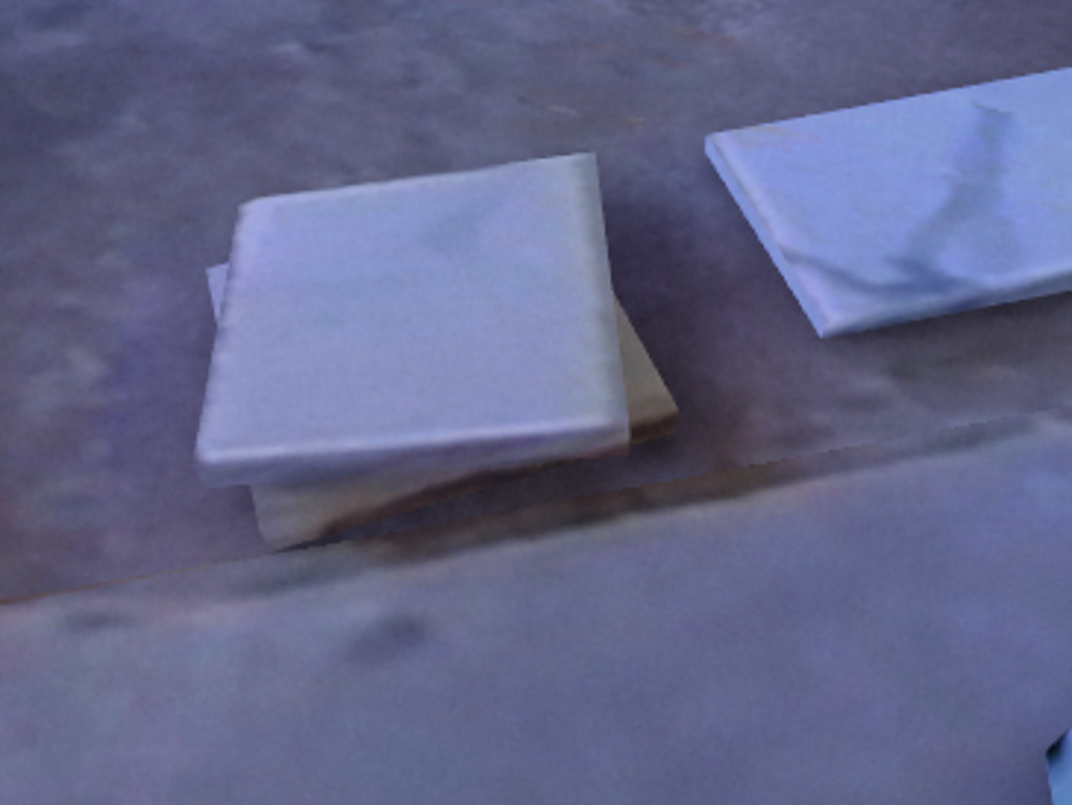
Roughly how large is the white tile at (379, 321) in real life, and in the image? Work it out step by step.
Physical size ≈ 10.2 cm
Edges: (217, 334), (613, 303)
Size in pixels = √((613 - 217)² + (334 - 303)²) = 397 px
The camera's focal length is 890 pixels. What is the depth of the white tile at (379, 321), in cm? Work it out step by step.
Depth = focal length · physical size / size in pixels = 890 · 10.2 / 397 = 22.9 cm
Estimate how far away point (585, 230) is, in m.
0.23
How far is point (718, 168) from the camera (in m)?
0.26
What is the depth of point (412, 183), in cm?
25.7
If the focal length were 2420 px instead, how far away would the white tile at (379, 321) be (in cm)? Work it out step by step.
Depth = focal length · physical size / size in pixels = 2420 · 10.2 / 397 = 62.2 cm
